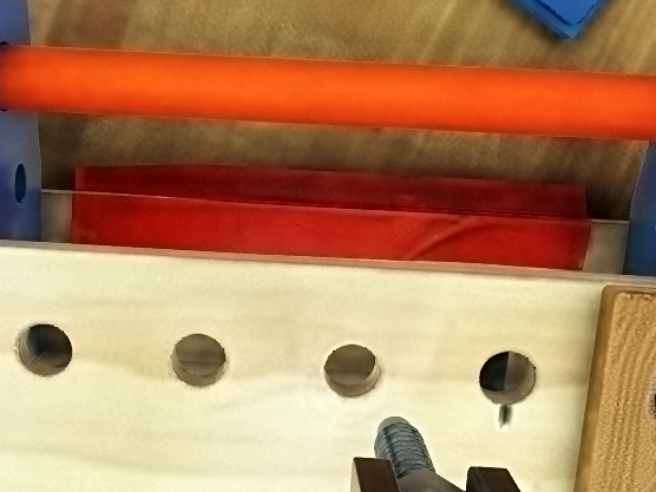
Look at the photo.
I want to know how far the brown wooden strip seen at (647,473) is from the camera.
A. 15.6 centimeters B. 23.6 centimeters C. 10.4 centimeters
B
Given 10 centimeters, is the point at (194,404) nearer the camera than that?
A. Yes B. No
B
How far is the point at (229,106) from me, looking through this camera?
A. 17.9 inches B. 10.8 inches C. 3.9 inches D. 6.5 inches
B
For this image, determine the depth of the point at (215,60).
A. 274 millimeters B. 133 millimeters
A
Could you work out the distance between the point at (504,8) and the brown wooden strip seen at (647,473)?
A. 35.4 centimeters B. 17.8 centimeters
B
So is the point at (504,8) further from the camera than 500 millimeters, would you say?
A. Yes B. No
B
